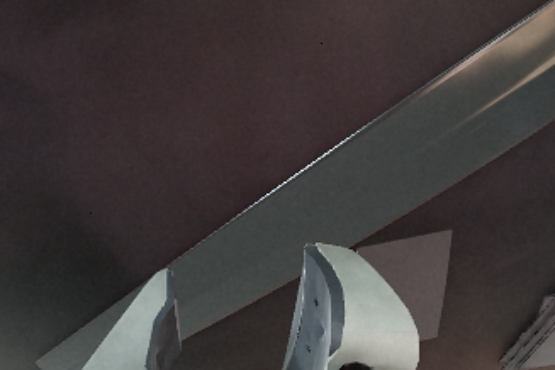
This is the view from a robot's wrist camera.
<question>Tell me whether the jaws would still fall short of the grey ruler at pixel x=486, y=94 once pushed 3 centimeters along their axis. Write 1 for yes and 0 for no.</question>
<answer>0</answer>
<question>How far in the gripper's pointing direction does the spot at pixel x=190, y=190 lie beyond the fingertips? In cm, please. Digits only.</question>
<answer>2.5</answer>
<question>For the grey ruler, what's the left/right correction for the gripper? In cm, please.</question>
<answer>right 7.4</answer>
